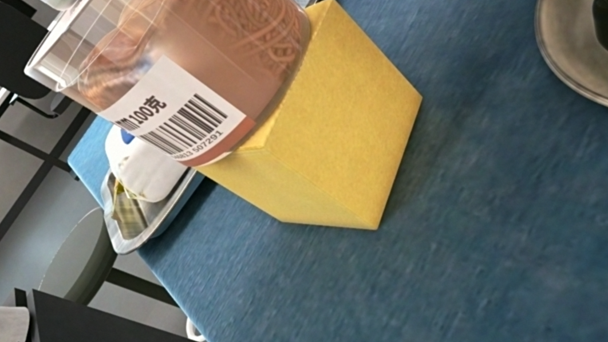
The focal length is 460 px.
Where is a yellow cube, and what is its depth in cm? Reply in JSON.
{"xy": [317, 148], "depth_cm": 17.4}
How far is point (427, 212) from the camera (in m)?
0.184
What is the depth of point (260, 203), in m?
0.227
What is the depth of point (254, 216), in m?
0.266
